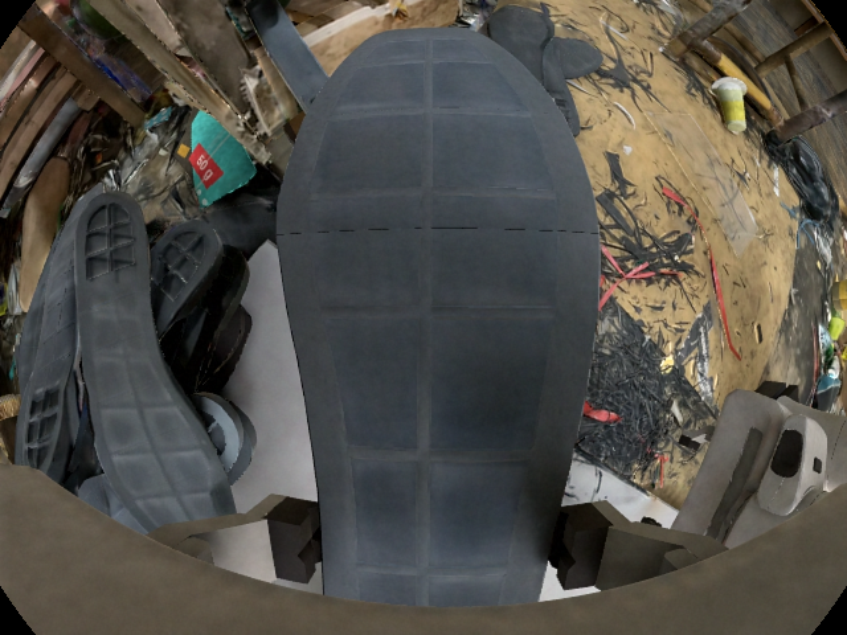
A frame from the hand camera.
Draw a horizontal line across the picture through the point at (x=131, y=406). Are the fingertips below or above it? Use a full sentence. In the picture, the fingertips are below the point at (x=131, y=406).
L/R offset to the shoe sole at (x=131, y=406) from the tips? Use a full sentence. The left-right offset of the shoe sole at (x=131, y=406) with respect to the end effector is 21.0 centimetres to the left.
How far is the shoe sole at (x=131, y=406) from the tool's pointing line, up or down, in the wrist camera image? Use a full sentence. In the gripper frame, the vertical correction needed to align with the shoe sole at (x=131, y=406) is 0.4 centimetres up.
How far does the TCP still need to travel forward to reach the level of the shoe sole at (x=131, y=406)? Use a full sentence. Along where the gripper points, the separation between its tips and the shoe sole at (x=131, y=406) is 8.3 centimetres.
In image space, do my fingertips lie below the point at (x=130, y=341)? Yes.
